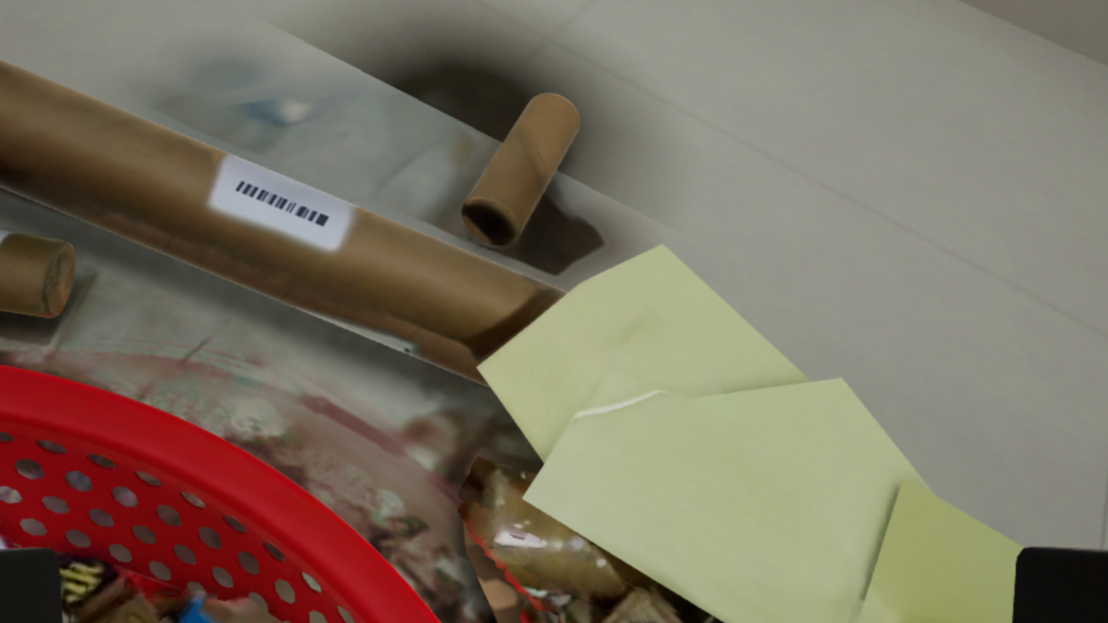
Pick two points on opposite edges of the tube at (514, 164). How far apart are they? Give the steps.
Actual size ≈ 4.8 cm
Opposite edges: (496, 154), (548, 183)
Size in pixels = √((548 − 496)² + (183 − 154)²) = 60 px
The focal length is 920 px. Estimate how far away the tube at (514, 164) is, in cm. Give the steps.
Depth = focal length × actual size ÷ size in pixels = 920 × 4.8 ÷ 60 = 73.6 cm
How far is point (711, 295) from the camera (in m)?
0.585
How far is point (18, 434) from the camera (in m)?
0.343
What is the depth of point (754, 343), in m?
0.581
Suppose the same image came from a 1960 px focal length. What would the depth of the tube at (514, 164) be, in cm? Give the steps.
Depth = focal length × actual size ÷ size in pixels = 1960 × 4.8 ÷ 60 = 156.8 cm
